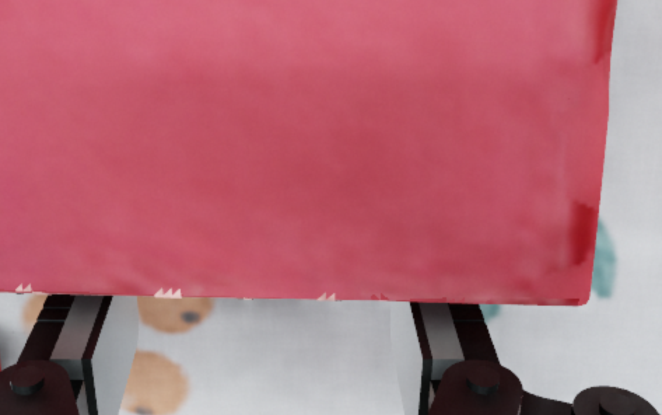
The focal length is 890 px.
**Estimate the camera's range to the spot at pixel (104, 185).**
5.6 in

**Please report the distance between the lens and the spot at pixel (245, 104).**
5.4 in

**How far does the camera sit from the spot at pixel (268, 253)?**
5.7 in

